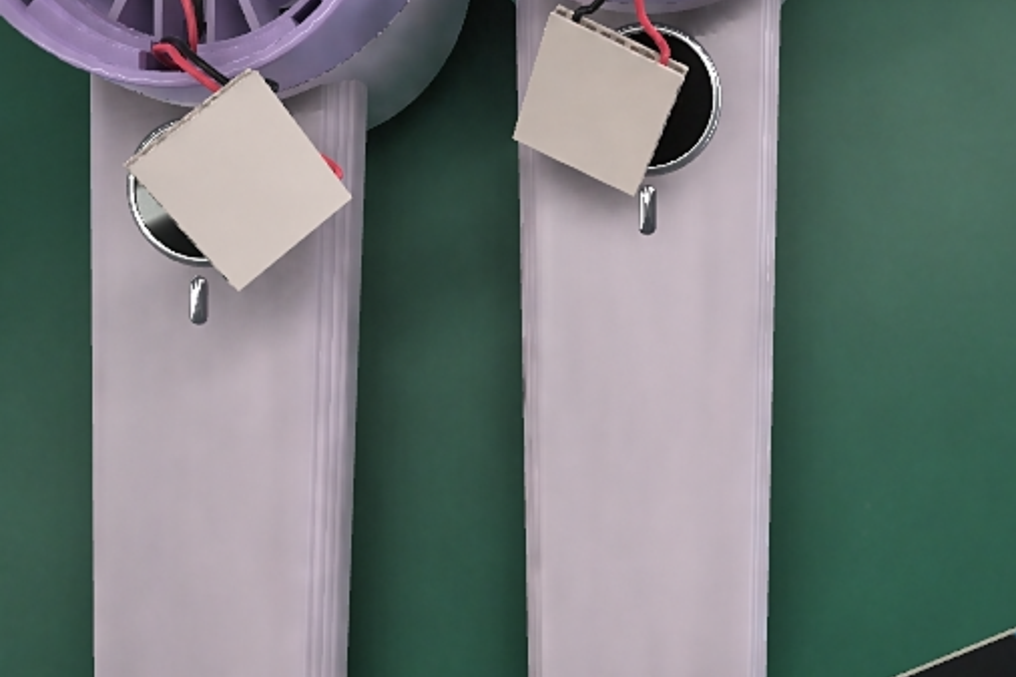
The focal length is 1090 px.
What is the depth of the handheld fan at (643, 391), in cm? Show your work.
Actual size ≈ 4.0 cm
Edge pixels: (524, 391), (770, 391)
Size in pixels = 770 − 524 = 246 px
Depth = focal length × actual size ÷ size in pixels = 1090 × 4.0 ÷ 246 = 17.7 cm
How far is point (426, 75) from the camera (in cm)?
19.6
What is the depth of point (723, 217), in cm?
17.0
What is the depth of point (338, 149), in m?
0.171
